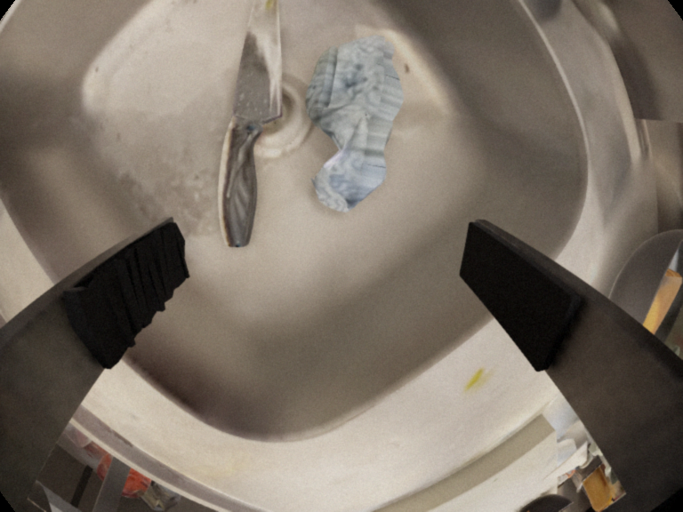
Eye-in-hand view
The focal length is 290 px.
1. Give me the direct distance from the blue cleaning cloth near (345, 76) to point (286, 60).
0.08 m
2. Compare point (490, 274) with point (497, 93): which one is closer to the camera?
point (490, 274)
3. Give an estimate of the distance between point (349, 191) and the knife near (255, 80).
0.15 m
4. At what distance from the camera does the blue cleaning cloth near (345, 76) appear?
0.20 m
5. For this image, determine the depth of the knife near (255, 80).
0.23 m
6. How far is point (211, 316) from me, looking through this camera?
0.27 m
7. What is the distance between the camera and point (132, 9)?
0.16 m
